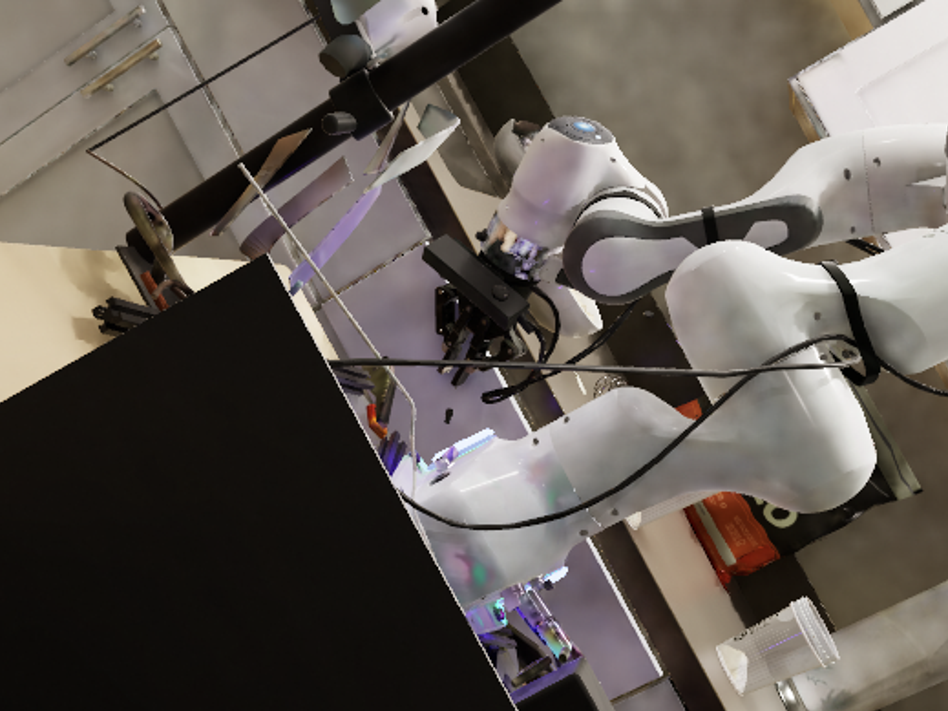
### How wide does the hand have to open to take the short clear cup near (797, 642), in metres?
0.08

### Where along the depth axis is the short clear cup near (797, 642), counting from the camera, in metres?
1.73

